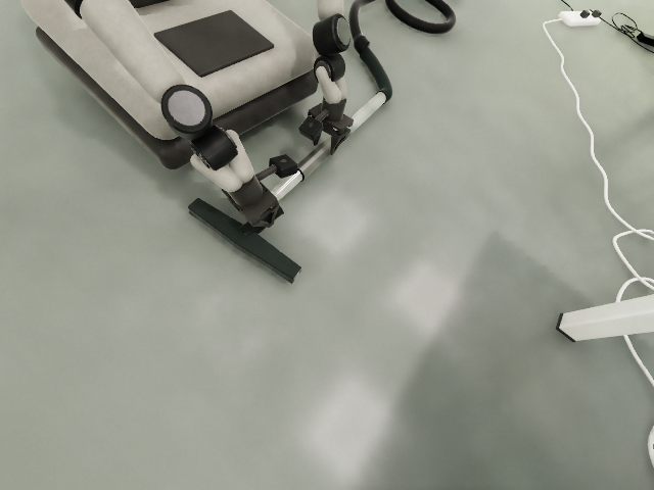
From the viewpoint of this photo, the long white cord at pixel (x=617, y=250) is 870 millimeters away.
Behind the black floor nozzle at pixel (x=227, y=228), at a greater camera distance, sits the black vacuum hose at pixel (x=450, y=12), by 679 millimeters.
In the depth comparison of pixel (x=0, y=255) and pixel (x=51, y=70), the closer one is pixel (x=0, y=255).
